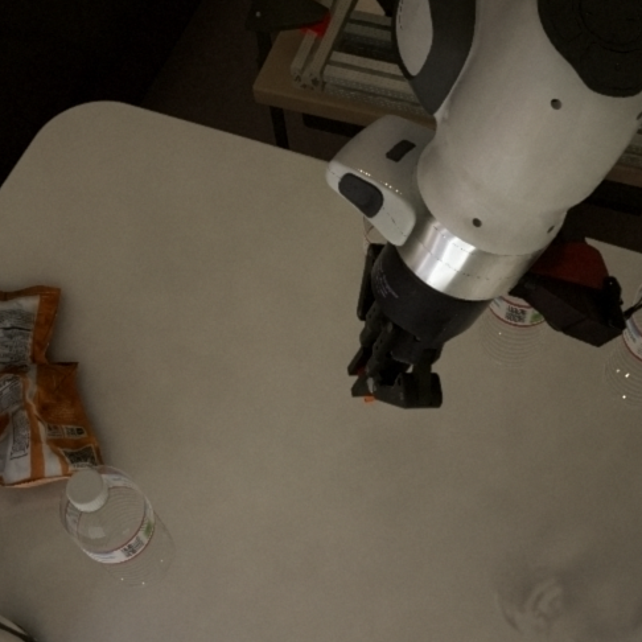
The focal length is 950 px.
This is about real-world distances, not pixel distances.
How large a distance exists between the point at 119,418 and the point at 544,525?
1.345 ft

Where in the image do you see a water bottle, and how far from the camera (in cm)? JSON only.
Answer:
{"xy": [118, 530], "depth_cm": 69.9}

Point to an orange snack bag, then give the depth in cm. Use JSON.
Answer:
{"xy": [35, 453], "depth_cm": 84.0}

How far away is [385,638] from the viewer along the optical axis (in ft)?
2.643

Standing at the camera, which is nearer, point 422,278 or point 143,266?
point 422,278

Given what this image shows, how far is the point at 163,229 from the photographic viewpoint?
101.8 cm

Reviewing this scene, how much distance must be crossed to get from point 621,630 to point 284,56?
76.5cm

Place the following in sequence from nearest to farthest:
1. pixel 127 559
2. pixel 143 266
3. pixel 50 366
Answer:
1. pixel 127 559
2. pixel 50 366
3. pixel 143 266

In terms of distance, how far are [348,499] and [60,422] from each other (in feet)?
0.921

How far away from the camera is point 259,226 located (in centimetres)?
101.2

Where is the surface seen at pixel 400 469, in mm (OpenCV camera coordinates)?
(74, 137, 875)

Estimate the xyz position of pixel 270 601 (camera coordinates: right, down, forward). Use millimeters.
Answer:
(-44, 244, 826)

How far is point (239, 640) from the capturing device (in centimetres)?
81.2

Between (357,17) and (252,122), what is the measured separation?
2.989ft

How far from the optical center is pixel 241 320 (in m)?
0.959

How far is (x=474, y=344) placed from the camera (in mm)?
931

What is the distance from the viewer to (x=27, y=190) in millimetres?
1054

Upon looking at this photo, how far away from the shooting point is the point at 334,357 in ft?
3.062

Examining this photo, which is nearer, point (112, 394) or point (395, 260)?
point (395, 260)
